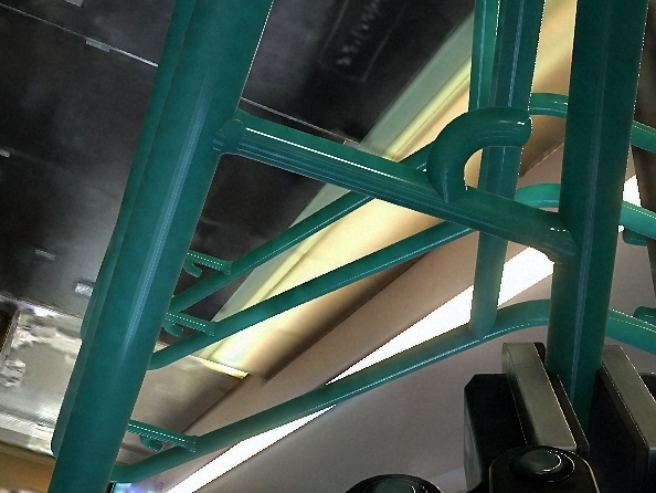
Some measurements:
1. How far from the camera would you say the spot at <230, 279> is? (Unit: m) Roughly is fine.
0.50 m
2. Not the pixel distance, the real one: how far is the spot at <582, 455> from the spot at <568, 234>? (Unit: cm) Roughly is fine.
3 cm
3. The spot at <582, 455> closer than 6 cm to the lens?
no
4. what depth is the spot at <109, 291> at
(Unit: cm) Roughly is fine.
14 cm
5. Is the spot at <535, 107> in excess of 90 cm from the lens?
no
